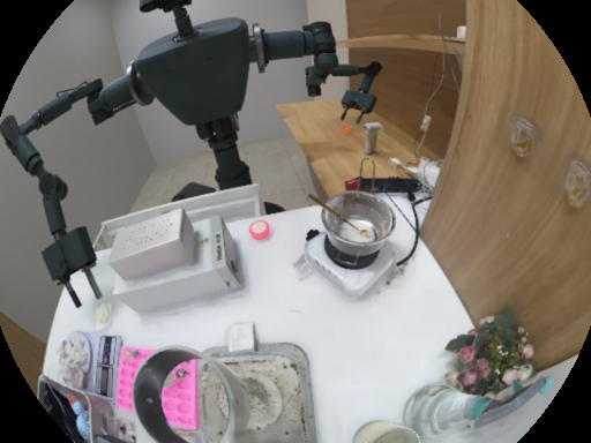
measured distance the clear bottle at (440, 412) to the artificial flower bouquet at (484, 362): 3 in.
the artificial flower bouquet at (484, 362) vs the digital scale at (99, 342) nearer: The artificial flower bouquet.
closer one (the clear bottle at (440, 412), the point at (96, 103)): The clear bottle at (440, 412).
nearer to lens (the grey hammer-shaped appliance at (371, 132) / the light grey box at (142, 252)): The light grey box.
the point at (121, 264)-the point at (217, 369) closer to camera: The point at (217, 369).
